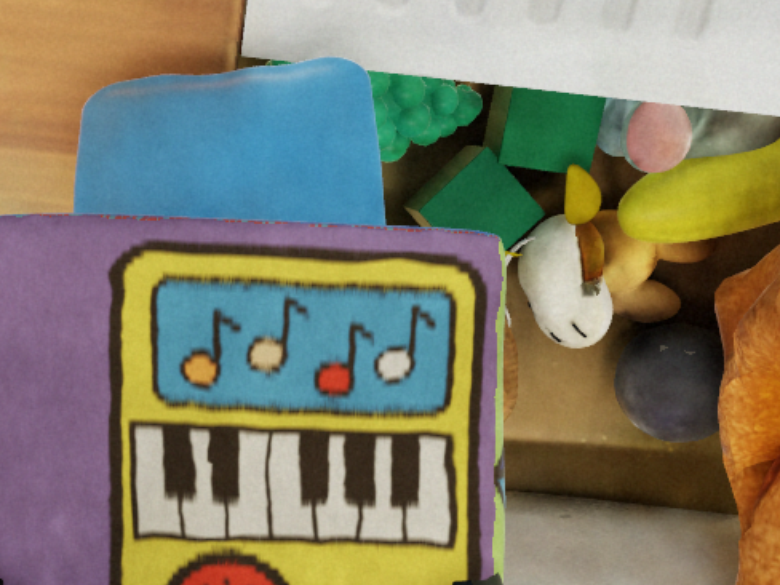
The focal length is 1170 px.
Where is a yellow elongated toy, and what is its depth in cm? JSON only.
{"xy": [752, 197], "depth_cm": 36.3}
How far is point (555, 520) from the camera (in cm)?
41.0
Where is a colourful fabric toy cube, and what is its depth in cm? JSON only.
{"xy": [277, 389], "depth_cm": 15.7}
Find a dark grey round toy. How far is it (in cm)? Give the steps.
Pixel: (672, 370)
Edge pixels: (663, 440), (673, 323)
Size in the image = sqrt((673 - 663)**2 + (440 - 323)**2) = 117 px
Actual size ~ 4.0 cm
Depth = focal length * actual size / size in the image = 1170 * 4.0 / 117 = 40.0 cm
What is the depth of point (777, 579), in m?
0.352
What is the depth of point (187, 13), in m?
0.277
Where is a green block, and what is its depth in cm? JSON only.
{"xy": [480, 203], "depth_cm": 37.2}
